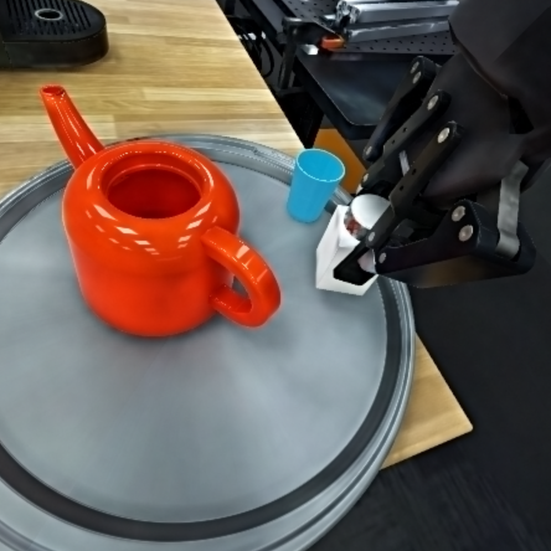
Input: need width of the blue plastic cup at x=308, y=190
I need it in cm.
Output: 3.7 cm
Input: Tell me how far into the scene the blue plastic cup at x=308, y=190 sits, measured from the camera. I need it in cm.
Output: 28.1 cm
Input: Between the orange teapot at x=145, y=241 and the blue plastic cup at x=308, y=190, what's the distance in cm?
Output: 15.6 cm
